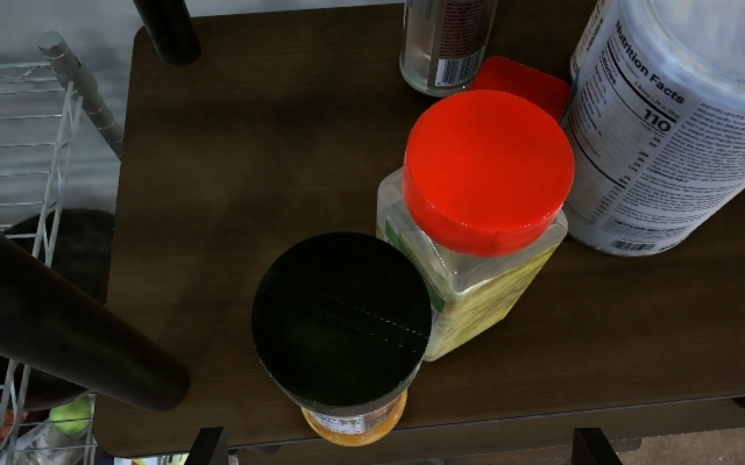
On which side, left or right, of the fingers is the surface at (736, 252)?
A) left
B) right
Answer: B
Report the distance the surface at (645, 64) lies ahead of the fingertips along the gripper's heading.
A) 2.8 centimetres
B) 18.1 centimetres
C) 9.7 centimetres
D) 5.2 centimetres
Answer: C
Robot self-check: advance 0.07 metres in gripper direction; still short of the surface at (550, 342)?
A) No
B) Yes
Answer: B
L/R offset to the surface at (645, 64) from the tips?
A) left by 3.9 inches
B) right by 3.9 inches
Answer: B
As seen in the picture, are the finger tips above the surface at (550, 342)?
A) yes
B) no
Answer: B
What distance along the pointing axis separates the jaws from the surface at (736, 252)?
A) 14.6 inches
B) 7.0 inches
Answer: B
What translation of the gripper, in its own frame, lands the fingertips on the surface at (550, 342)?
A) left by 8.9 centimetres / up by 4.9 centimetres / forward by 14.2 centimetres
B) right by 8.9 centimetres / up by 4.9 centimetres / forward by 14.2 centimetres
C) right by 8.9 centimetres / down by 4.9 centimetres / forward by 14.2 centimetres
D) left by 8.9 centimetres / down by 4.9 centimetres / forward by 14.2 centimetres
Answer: C
